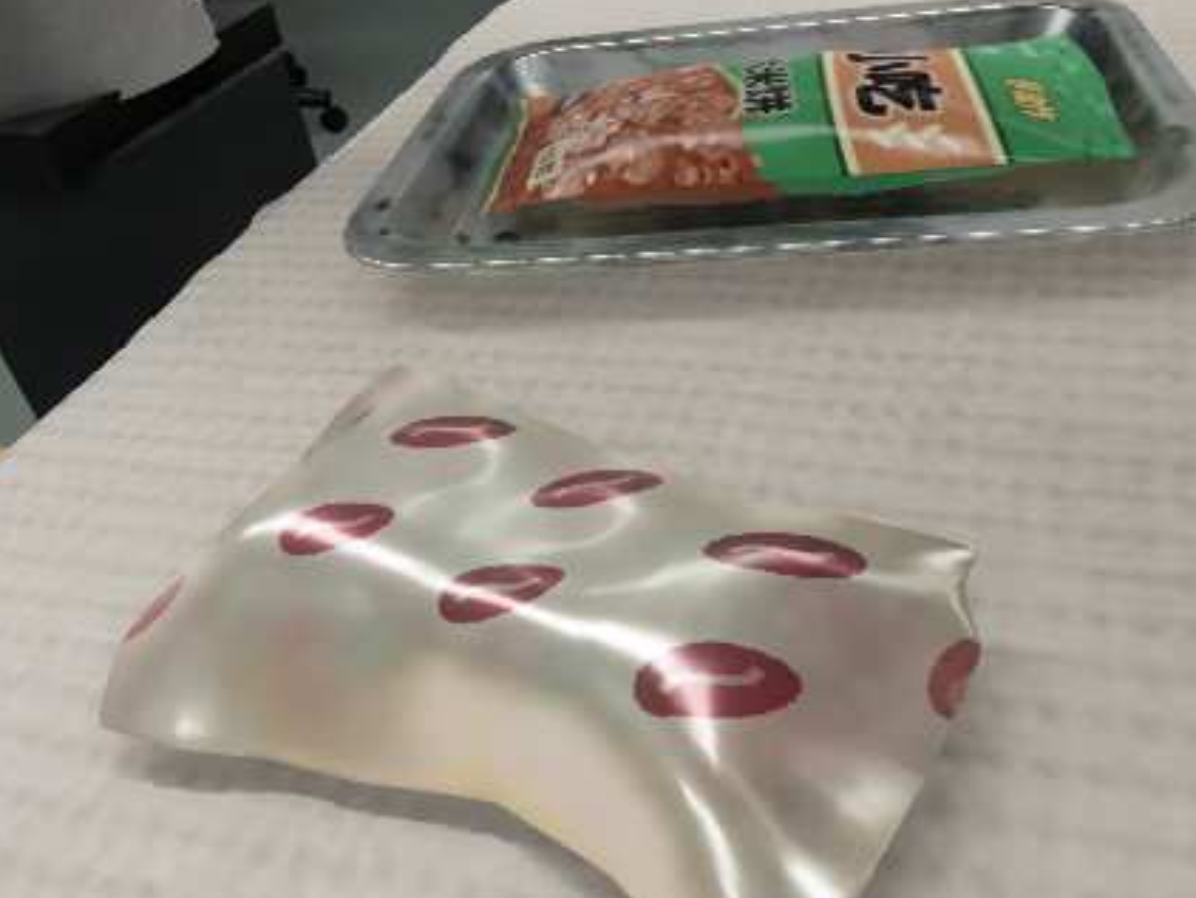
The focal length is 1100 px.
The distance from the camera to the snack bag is 36.2 cm.
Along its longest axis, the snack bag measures 20.5 cm.
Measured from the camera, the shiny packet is 16.0 cm away.
